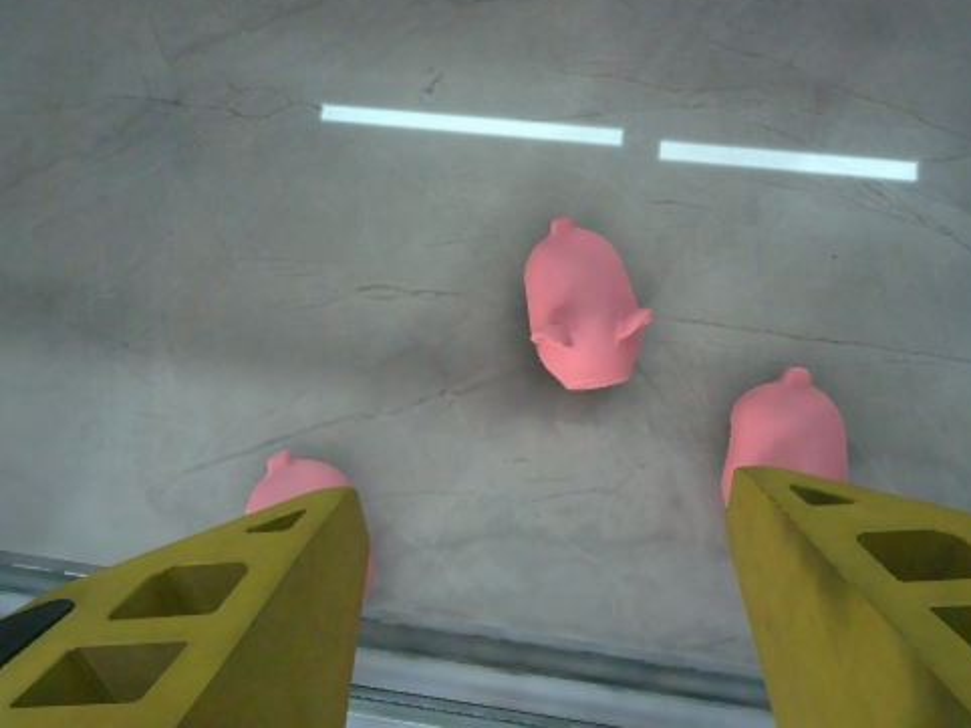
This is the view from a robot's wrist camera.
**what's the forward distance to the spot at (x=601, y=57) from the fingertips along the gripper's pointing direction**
Approx. 16.8 cm.

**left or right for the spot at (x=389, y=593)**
Left.

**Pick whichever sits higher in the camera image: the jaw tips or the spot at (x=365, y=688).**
The jaw tips.

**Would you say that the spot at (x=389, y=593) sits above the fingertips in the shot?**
No.

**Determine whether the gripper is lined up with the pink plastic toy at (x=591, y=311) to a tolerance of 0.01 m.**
No.

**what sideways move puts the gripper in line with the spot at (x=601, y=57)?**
2.6 cm right.

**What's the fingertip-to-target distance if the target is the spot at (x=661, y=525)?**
Approx. 10.3 cm.

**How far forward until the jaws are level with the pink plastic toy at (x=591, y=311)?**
Approx. 8.2 cm.

